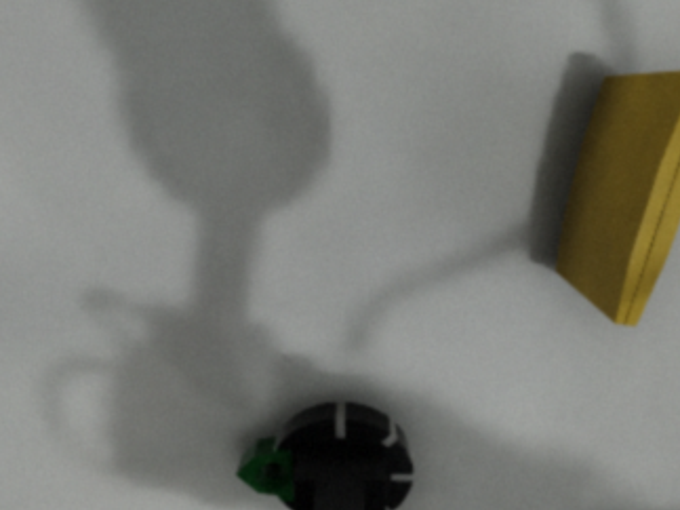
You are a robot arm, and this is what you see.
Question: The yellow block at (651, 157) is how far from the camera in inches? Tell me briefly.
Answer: Roughly 3.1 in from the viewpoint.

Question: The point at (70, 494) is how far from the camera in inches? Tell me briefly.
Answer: Roughly 5.5 in from the viewpoint.

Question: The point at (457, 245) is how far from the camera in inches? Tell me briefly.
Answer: Roughly 4.3 in from the viewpoint.

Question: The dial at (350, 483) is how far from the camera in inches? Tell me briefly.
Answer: Roughly 4.2 in from the viewpoint.

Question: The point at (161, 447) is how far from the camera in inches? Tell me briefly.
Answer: Roughly 5.2 in from the viewpoint.

